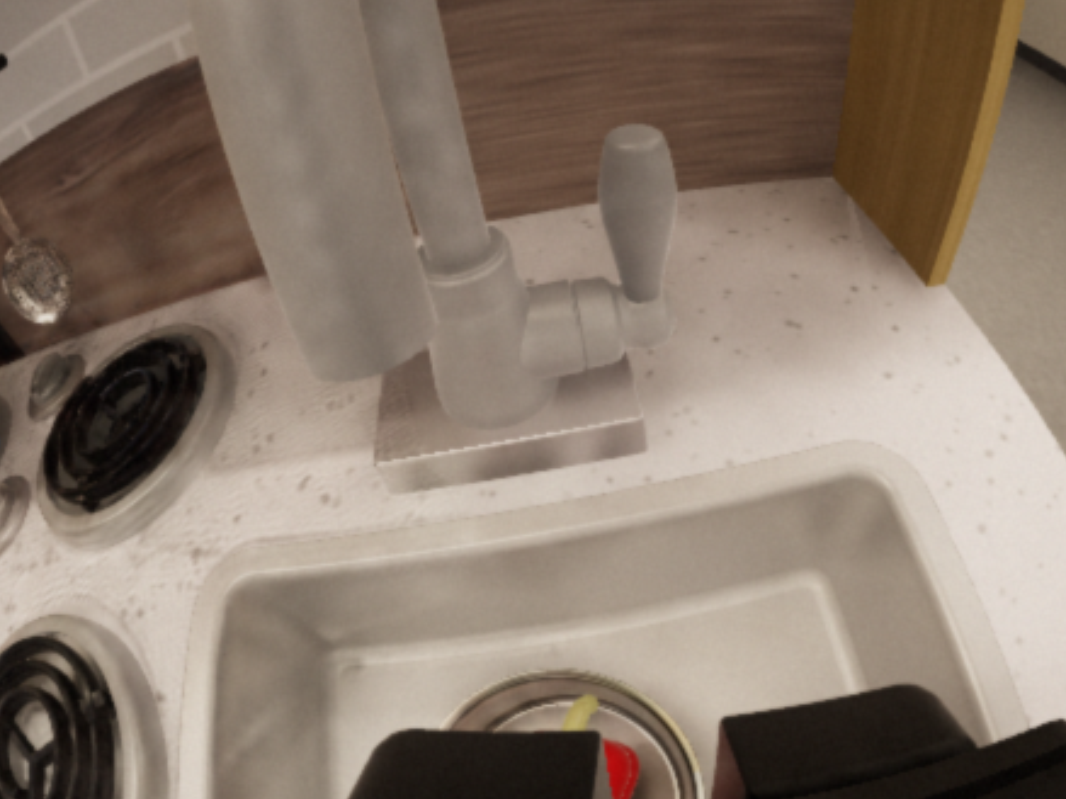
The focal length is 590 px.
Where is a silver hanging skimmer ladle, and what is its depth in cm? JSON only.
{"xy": [64, 282], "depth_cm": 20.7}
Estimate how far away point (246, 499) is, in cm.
19.8
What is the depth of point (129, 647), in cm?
15.6
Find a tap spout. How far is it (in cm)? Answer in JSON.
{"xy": [309, 161], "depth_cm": 5.0}
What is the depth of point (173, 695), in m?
0.145
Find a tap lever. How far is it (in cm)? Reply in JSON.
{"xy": [634, 161], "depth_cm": 13.9}
